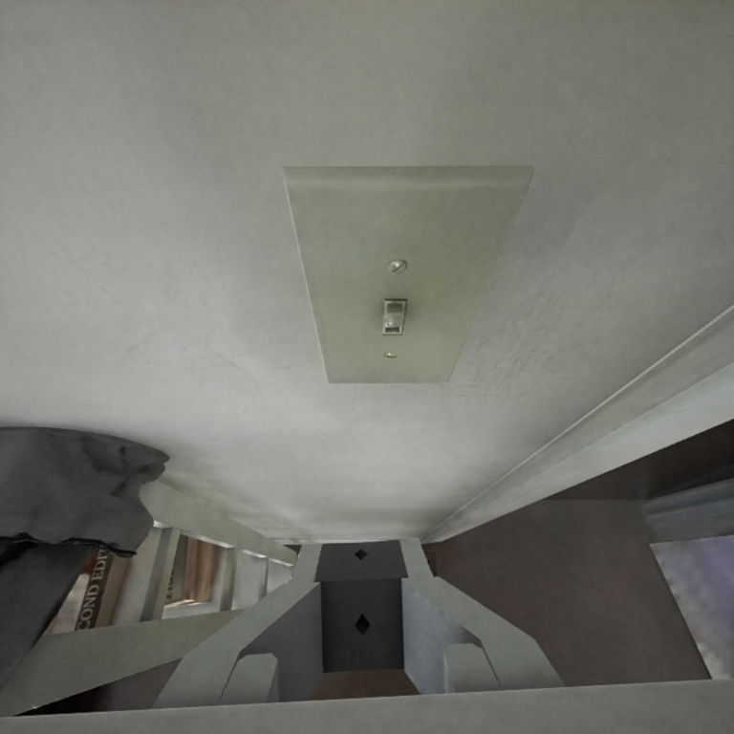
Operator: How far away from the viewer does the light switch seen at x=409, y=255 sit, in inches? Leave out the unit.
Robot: 4.7
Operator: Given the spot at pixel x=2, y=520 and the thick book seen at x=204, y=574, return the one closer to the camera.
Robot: spot at pixel x=2, y=520
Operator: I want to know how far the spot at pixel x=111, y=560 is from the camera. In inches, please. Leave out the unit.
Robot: 14.7
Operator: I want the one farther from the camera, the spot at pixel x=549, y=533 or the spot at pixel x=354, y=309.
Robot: spot at pixel x=549, y=533
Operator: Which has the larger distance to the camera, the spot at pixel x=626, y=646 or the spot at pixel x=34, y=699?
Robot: spot at pixel x=626, y=646
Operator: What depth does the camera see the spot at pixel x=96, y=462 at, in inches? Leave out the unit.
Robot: 10.8
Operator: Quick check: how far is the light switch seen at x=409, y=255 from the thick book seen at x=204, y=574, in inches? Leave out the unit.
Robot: 26.6
